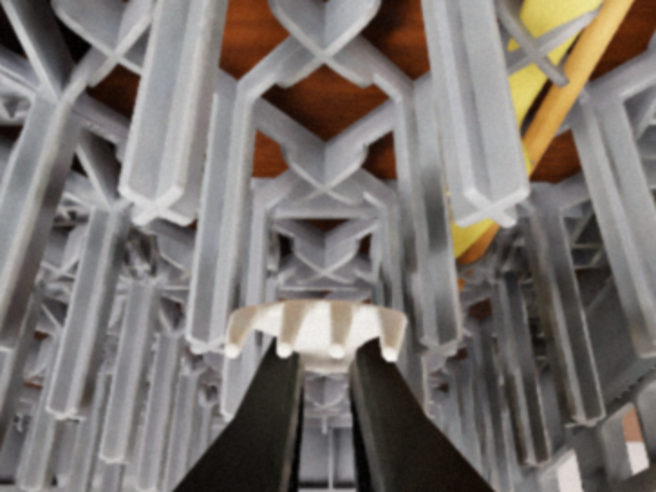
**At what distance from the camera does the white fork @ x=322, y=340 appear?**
Looks like 113 millimeters.

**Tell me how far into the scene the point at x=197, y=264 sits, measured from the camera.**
The camera is 149 millimeters from the point at x=197, y=264.

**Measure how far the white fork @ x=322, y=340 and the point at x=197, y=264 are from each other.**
It's about 49 millimeters.

